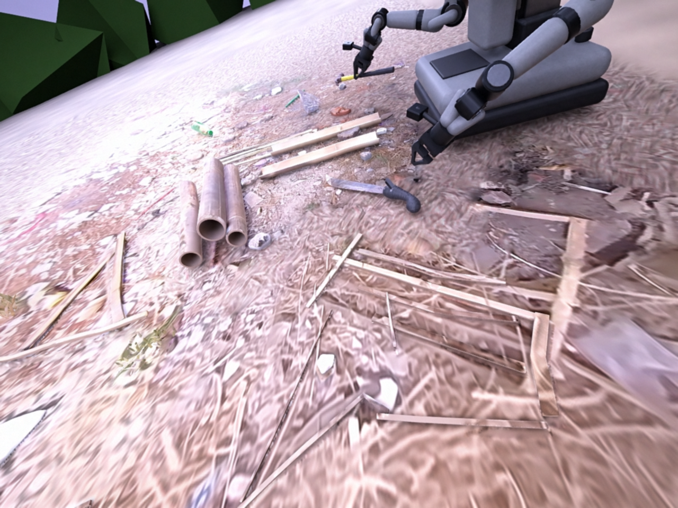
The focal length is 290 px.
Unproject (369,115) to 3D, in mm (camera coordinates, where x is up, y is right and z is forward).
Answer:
(629, 141, 1321)

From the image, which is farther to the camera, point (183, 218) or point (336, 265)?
point (183, 218)

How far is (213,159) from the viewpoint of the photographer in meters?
1.257

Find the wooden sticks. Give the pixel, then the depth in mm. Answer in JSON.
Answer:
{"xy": [117, 286], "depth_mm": 998}

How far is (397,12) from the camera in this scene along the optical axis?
1140 mm

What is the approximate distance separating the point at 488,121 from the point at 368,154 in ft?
1.333

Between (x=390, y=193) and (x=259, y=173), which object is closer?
(x=390, y=193)

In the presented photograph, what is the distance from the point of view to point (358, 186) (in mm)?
995

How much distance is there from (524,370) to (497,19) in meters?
0.976

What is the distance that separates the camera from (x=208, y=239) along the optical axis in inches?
35.38

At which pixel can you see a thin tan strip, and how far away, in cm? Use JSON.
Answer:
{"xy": [546, 405], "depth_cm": 46.2}

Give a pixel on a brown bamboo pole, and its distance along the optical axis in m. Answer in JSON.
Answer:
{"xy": [188, 259], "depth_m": 0.954}

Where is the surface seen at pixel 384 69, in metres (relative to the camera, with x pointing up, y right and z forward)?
(0.838, 0.208, 1.317)

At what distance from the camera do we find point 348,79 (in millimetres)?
1402

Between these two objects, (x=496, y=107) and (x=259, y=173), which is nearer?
(x=496, y=107)

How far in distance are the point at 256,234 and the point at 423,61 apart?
932 mm

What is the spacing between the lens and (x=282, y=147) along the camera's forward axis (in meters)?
1.392

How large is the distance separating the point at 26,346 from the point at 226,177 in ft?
2.764

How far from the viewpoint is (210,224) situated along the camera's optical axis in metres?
0.969

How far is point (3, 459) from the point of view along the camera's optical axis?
26.38 inches

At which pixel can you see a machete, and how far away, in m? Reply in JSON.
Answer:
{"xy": [412, 202], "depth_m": 0.825}
